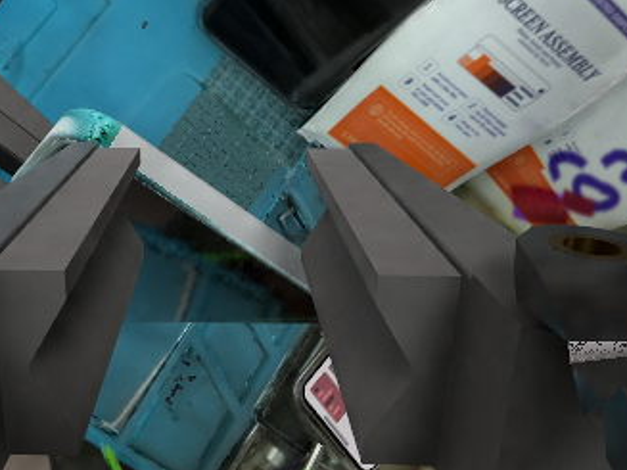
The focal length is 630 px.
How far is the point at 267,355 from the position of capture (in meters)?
0.323

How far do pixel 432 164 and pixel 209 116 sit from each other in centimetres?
11.6

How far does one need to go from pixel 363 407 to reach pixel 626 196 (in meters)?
0.338

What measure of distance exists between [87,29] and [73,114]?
0.192 metres

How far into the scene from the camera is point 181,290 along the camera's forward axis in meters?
0.192

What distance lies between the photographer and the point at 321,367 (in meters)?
0.317

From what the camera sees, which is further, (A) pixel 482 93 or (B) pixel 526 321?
(A) pixel 482 93

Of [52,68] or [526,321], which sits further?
[52,68]

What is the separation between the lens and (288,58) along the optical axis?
0.323 m

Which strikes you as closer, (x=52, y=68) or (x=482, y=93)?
(x=52, y=68)

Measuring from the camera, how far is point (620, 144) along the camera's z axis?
0.343 m

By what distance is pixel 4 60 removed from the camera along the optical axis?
270mm

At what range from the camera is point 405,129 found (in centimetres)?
32.6

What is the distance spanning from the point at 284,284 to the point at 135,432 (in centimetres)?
18.2

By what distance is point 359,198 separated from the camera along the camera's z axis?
0.084 m

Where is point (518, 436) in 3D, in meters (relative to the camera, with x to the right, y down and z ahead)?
(0.015, 0.015, 0.053)

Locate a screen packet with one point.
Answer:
[430,102]

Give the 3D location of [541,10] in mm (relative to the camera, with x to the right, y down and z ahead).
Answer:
(92, -94, 282)
